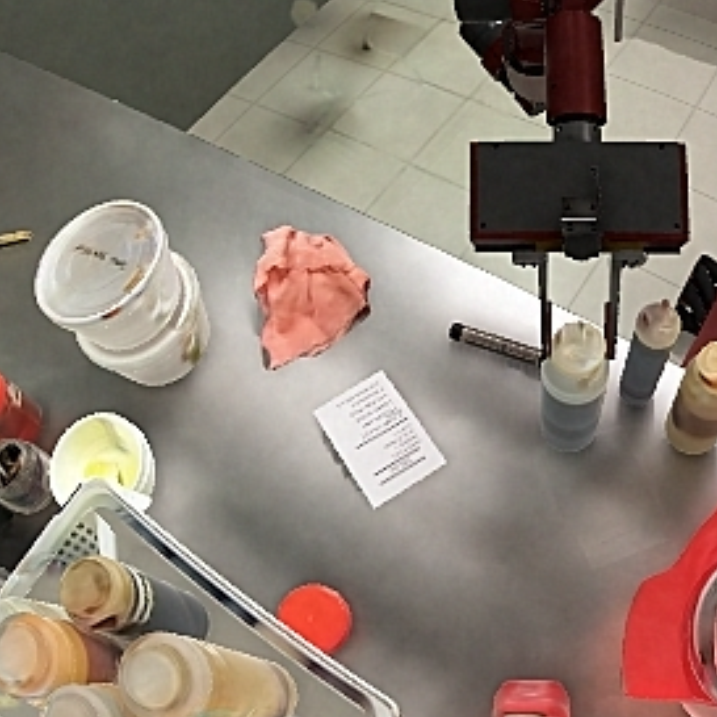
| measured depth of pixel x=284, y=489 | 69.4 centimeters |
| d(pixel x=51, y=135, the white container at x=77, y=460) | 58.1 centimeters |
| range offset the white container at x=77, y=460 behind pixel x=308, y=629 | 10.8 centimeters |
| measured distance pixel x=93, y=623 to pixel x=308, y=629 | 19.5 centimeters |
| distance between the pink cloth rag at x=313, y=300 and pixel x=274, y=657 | 35.4 centimeters |
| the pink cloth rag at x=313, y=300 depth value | 75.2 centimeters |
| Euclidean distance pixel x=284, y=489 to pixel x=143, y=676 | 29.5 centimeters |
